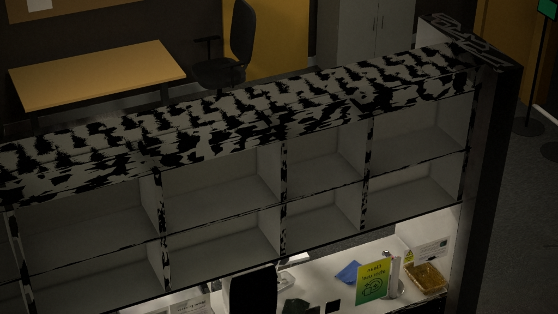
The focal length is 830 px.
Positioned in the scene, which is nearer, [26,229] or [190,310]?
[26,229]

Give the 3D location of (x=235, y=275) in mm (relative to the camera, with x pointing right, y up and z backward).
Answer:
(-222, -596, -4201)

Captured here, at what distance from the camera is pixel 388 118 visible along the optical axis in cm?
428.7

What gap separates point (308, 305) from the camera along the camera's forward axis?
15.573 feet

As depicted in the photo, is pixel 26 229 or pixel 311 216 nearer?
pixel 26 229

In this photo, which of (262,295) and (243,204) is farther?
(262,295)

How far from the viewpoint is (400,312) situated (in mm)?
4761

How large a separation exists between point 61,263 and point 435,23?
234.2 cm

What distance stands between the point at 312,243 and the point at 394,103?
83.3cm

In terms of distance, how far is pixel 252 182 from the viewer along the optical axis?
401.3cm

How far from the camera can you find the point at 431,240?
16.024 ft

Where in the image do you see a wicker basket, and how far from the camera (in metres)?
(428, 285), 4.889 metres

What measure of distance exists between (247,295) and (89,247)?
887mm

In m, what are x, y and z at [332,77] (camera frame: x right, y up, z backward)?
(0.258, 0.381, -3.991)

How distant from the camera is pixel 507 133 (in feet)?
13.73

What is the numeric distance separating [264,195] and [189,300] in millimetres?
615

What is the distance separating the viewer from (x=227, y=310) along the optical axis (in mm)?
4165

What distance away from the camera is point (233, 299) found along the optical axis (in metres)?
4.09
